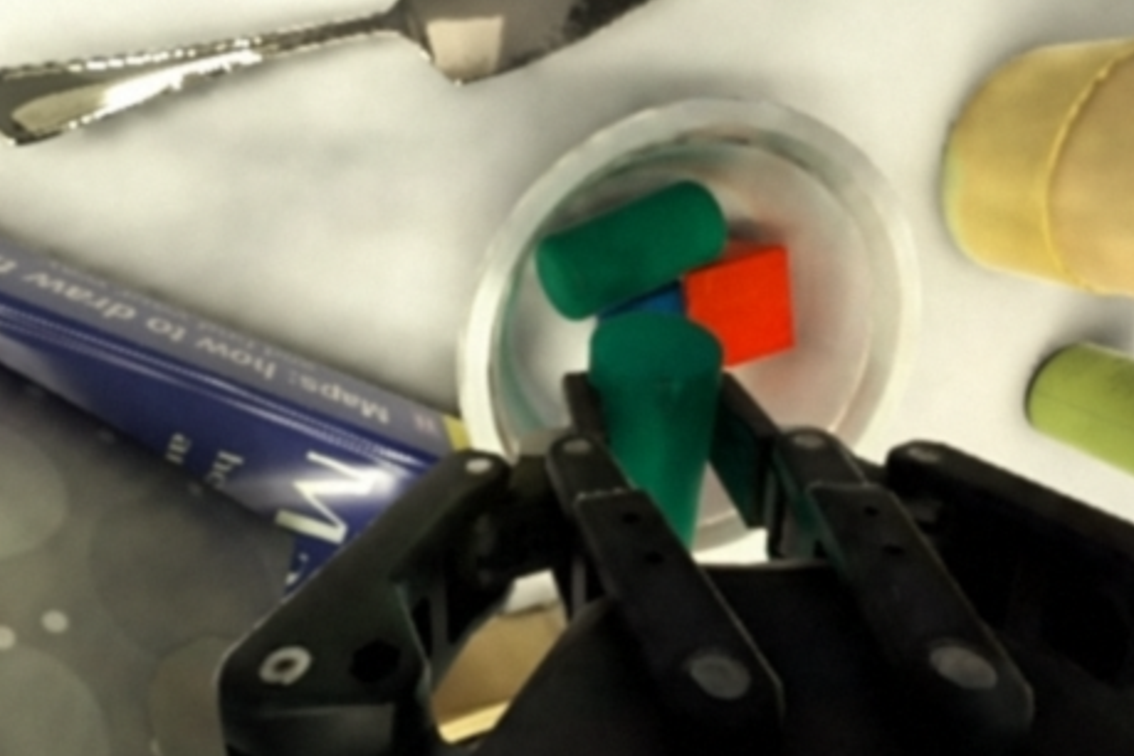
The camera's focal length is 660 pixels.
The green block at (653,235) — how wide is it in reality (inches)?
1.2
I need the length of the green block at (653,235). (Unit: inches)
2.6
